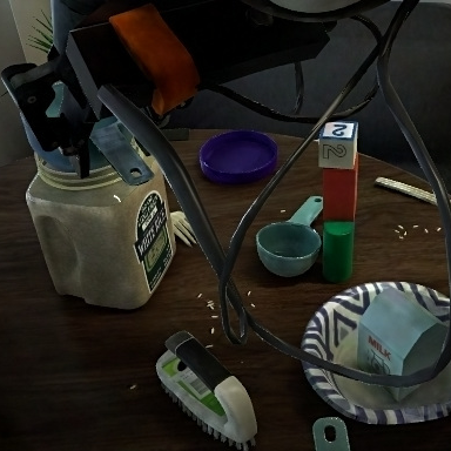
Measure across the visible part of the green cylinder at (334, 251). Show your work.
Real span: about 2.7 cm
Endpoints: (323, 251), (352, 251)
Span in pixels = 352 - 323 = 29 px
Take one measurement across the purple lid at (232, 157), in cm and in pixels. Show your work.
Real span: about 9.6 cm
Endpoints: (199, 157), (278, 157)
Span in pixels = 278 - 199 = 79 px
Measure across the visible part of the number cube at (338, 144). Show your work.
Real span: about 3.3 cm
Endpoints: (318, 143), (356, 145)
Span in pixels = sqrt((356 - 318)^2 + (145 - 143)^2) = 38 px
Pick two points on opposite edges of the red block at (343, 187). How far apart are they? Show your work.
Real span: about 3.0 cm
Endpoints: (323, 187), (356, 187)
Span in pixels = 356 - 323 = 33 px
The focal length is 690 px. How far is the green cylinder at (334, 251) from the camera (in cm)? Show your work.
Depth = focal length * real span / span in pixels = 690 * 2.7 / 29 = 64.2 cm
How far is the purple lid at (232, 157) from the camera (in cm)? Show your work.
Depth = focal length * real span / span in pixels = 690 * 9.6 / 79 = 83.8 cm
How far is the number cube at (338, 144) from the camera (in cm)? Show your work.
Depth = focal length * real span / span in pixels = 690 * 3.3 / 38 = 59.9 cm
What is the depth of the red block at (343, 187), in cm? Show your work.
Depth = focal length * real span / span in pixels = 690 * 3.0 / 33 = 62.7 cm
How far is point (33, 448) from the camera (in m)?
0.541
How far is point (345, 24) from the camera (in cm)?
188.2
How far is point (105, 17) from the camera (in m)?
0.349
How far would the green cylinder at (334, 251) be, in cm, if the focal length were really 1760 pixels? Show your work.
Depth = focal length * real span / span in pixels = 1760 * 2.7 / 29 = 163.9 cm
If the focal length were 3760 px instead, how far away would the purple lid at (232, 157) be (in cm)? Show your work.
Depth = focal length * real span / span in pixels = 3760 * 9.6 / 79 = 456.9 cm
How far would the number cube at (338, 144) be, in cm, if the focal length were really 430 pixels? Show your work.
Depth = focal length * real span / span in pixels = 430 * 3.3 / 38 = 37.3 cm
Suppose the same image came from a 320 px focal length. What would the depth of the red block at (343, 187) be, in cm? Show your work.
Depth = focal length * real span / span in pixels = 320 * 3.0 / 33 = 29.1 cm
